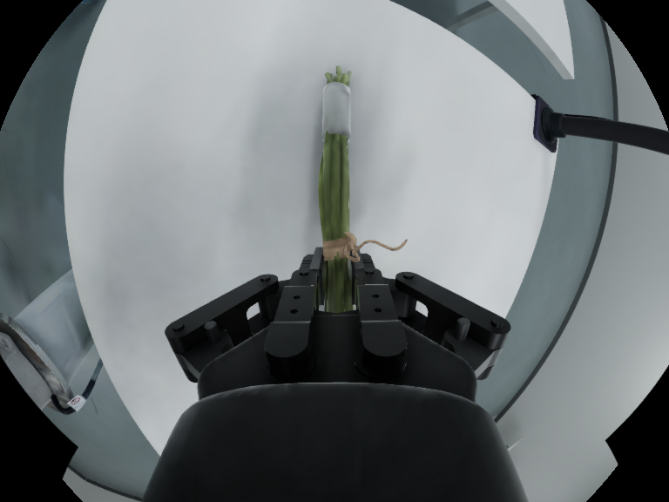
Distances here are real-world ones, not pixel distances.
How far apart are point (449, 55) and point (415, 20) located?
4.9 cm

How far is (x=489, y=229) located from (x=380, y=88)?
0.665ft

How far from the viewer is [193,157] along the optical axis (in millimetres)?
154

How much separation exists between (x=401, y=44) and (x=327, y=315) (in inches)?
8.92

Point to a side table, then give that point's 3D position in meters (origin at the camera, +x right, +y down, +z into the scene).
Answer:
[457,23], at (0.381, -0.701, 0.453)

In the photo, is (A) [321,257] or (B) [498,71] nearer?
(A) [321,257]

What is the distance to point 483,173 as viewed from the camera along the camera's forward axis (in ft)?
0.737

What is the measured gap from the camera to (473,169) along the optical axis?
0.219 metres

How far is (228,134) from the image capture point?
15.6cm

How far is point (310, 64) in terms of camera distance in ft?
0.493

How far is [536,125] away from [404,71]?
21.4cm

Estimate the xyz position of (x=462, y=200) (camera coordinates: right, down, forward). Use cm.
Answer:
(13.5, -5.3, 22.9)

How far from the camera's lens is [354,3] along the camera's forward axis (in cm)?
13.3

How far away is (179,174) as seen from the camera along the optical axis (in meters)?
0.155

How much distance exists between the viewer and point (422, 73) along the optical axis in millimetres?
171

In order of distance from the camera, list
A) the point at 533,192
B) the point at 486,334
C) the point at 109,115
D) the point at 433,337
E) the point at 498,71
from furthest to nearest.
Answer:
the point at 533,192
the point at 498,71
the point at 109,115
the point at 433,337
the point at 486,334

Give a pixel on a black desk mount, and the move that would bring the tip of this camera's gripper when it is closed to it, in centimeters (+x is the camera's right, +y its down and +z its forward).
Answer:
[550, 124], offset (29.0, -18.1, 5.1)

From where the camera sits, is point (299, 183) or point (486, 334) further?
point (299, 183)

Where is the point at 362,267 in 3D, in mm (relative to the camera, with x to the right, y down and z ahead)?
(14, 9, 125)
